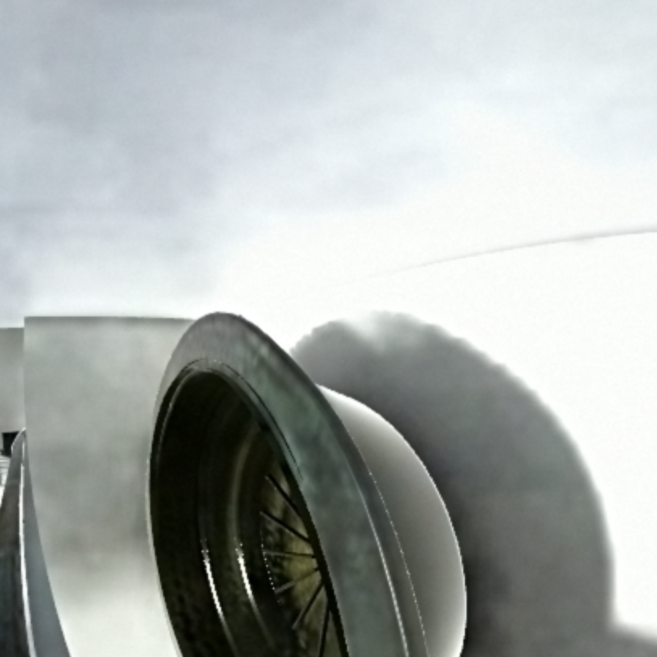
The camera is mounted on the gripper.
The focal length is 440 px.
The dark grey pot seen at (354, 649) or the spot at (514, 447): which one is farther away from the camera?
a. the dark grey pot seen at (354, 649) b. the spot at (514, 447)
b. the spot at (514, 447)
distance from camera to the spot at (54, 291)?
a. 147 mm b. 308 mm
a. 147 mm
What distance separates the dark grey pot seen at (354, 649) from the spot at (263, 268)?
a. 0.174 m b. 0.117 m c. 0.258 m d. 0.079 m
b. 0.117 m
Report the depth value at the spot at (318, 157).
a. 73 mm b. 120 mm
a. 73 mm
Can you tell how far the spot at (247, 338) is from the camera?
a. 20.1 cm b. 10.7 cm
b. 10.7 cm
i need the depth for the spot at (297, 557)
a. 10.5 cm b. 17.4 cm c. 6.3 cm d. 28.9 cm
b. 17.4 cm
